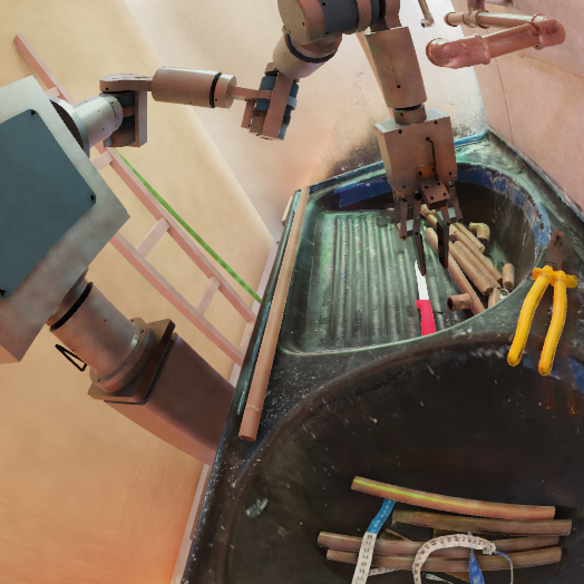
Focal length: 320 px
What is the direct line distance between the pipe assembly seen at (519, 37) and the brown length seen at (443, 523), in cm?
51.2 cm
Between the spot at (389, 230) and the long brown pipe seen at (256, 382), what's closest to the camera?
the long brown pipe seen at (256, 382)
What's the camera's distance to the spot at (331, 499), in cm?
36.6 cm
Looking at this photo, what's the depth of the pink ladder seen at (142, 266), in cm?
95.5 cm
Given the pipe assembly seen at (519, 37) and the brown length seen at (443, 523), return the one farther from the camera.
the brown length
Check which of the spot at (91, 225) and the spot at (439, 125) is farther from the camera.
the spot at (91, 225)
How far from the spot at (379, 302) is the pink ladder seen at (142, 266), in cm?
78.0 cm
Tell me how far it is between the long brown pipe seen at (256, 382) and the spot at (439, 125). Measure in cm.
36.4 cm
